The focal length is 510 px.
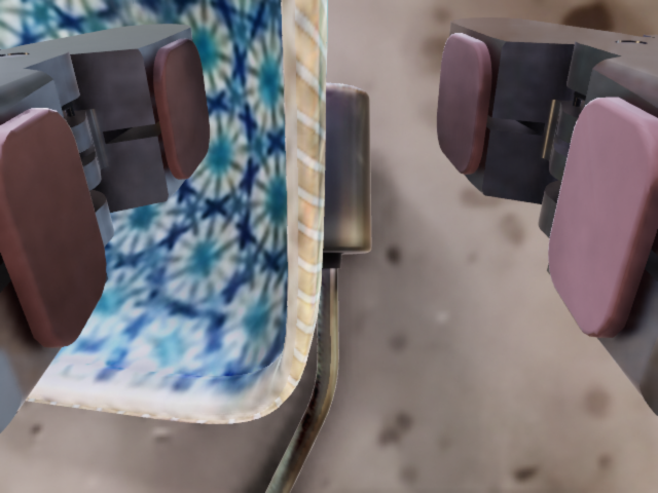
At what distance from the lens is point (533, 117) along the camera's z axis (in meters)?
0.10

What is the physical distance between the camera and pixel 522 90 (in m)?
0.10

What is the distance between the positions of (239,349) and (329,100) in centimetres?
10.7

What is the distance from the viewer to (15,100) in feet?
0.21

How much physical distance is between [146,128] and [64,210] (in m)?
0.05

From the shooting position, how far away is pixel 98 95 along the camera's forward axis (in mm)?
101

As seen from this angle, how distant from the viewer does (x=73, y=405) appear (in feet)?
0.60

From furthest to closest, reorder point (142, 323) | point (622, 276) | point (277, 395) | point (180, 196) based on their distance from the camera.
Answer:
point (180, 196)
point (142, 323)
point (277, 395)
point (622, 276)

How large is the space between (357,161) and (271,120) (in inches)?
1.57

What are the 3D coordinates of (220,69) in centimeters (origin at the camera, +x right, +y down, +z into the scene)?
(-4.9, -7.9, 22.9)

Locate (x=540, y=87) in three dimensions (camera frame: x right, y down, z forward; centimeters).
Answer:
(4.2, -3.1, 10.1)

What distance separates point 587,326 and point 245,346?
14.1 cm

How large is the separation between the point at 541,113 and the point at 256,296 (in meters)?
0.13

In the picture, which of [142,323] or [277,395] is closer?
[277,395]

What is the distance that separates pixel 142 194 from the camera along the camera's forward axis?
0.372 feet

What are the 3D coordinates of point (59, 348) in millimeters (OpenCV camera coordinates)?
(-37, 14, 71)

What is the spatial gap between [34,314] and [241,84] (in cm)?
18.1

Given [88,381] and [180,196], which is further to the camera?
[180,196]

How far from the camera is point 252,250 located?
220mm

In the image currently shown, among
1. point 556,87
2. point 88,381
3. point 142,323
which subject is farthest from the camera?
point 142,323

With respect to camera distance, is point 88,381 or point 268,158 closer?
point 88,381

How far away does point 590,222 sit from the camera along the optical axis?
68 mm

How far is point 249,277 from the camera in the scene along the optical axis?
0.21 metres
